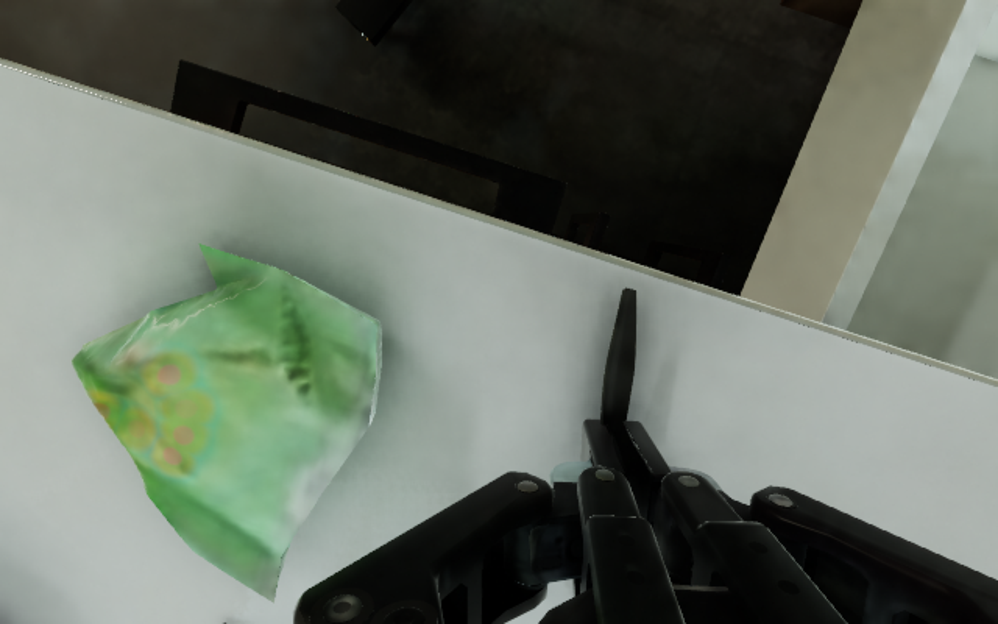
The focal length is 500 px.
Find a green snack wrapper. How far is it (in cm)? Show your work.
Position in the image: (244, 368)
Opposite edges: (98, 338), (339, 469)
Apparent span = sqrt((339 - 98)^2 + (469 - 338)^2) = 274 px
Real span ≈ 8.4 cm
Depth = focal length * real span / apparent span = 500 * 8.4 / 274 = 15.3 cm
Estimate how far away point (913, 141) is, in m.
0.21
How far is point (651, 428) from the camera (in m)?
0.17
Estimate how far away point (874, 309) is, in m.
0.31
